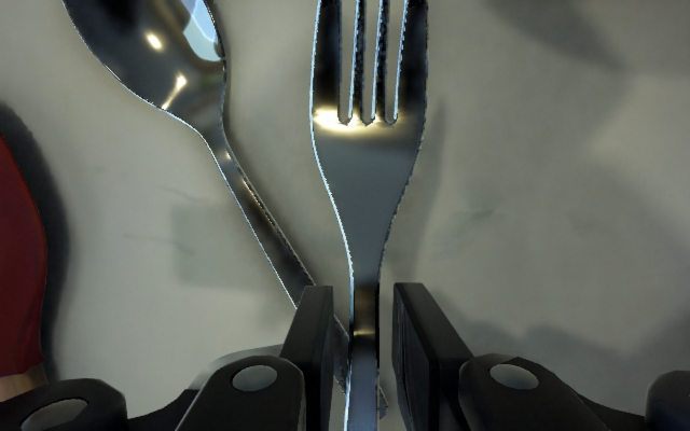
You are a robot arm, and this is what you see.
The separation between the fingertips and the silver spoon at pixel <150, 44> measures 11.3 cm.
